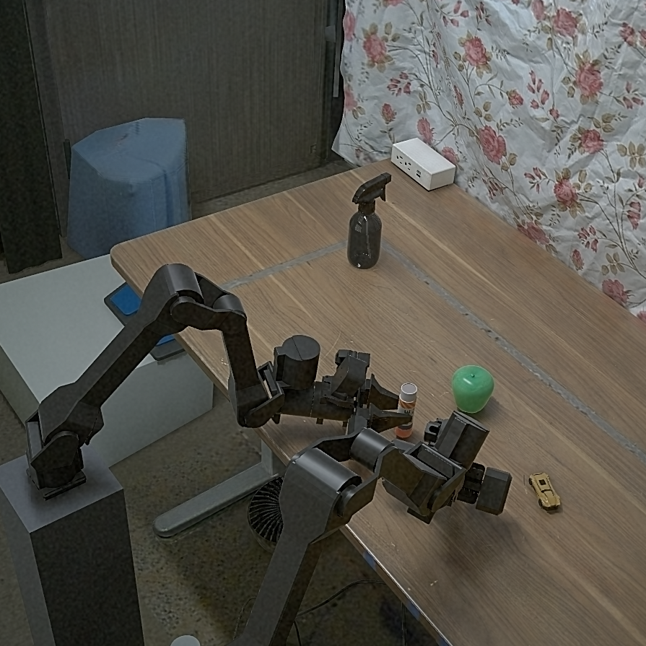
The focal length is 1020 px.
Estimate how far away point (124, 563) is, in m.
1.589
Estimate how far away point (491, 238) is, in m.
2.088
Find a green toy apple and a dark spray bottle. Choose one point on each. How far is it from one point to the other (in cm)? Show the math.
Green toy apple: at (474, 380), depth ≈ 164.4 cm
Dark spray bottle: at (359, 256), depth ≈ 193.2 cm
Offset across the image ≈ 30.0 cm
Depth offset = 193.2 - 164.4 = 28.8 cm
Distance = √(offset across the image² + depth offset²) = √(30.0² + 28.8²) = 41.6 cm
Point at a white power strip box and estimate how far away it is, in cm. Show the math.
Location: (437, 172)
Opposite edges: (394, 143), (448, 184)
Span in pixels = √((448 - 394)² + (184 - 143)²) = 68 px
True span ≈ 15.3 cm
Depth = focal length · true span / span in pixels = 1020 · 15.3 / 68 = 229.5 cm
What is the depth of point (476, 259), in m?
2.026
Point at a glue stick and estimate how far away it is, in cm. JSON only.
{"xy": [403, 408], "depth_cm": 157.8}
